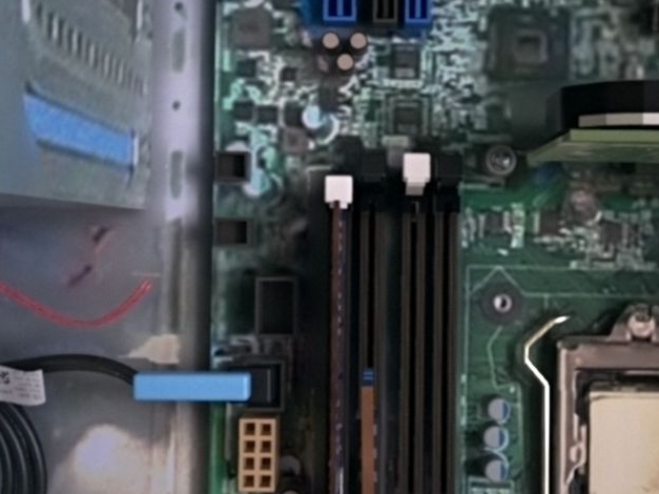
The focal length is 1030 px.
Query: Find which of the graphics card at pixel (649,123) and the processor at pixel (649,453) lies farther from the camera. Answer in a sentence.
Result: In terms of distance to the camera, between the graphics card at pixel (649,123) and the processor at pixel (649,453) the larger belongs to the processor.
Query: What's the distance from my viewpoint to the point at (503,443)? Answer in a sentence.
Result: The photo places the point at (503,443) at a depth of 27.8 cm.
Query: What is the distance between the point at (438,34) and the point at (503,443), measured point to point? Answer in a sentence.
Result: Between the point at (438,34) and the point at (503,443), the distance is 11.4 cm.
